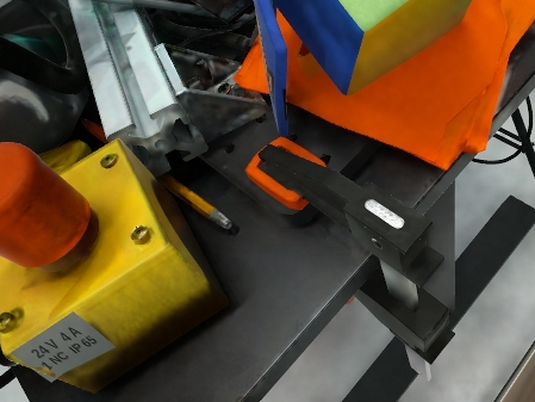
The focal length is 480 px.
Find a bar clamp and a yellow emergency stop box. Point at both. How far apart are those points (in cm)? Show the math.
Bar clamp: pixel (355, 211), depth ≈ 19.1 cm
Yellow emergency stop box: pixel (119, 257), depth ≈ 19.0 cm
Offset across the image ≈ 9.5 cm
Depth offset = 19.1 − 19.0 = 0.1 cm
Straight-line distance = √(offset across the image² + depth offset²) = √(9.5² + 0.1²) = 9.5 cm
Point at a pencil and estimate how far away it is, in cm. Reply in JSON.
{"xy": [219, 220], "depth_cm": 24.8}
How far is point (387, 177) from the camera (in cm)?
24.9
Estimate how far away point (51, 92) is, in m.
0.289
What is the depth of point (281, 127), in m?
0.240
